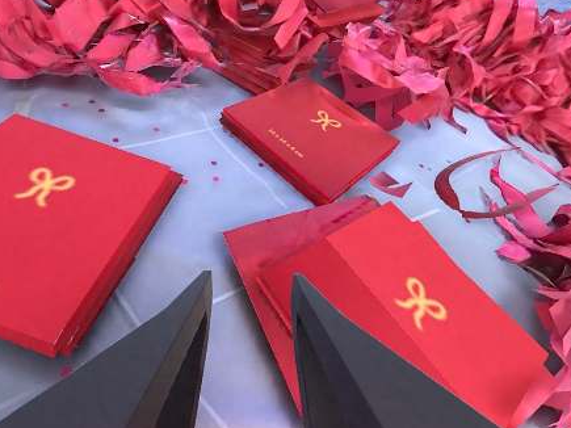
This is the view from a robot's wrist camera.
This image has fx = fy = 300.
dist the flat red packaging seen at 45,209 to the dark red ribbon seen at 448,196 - 361 mm
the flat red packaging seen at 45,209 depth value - 173 mm
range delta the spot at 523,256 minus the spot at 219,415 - 145 mm
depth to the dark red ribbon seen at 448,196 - 340 mm
